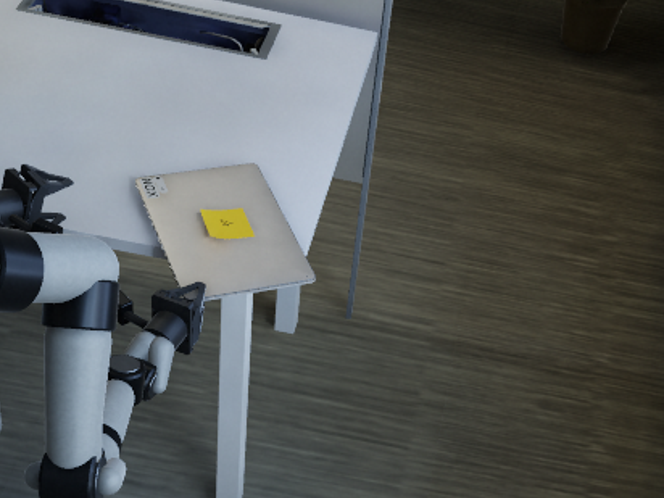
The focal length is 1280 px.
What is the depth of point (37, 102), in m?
2.339
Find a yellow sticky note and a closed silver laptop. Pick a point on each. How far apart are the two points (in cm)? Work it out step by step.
Yellow sticky note: pixel (221, 224), depth ~ 215.2 cm
Closed silver laptop: pixel (229, 276), depth ~ 206.7 cm
Difference in the image plane ~ 9.7 cm
Depth difference = 215.2 - 206.7 = 8.5 cm
Distance = sqrt(difference in the image plane**2 + depth difference**2) = sqrt(9.7**2 + 8.5**2) = 12.9 cm
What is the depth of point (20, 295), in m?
1.430
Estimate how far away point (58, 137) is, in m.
2.276
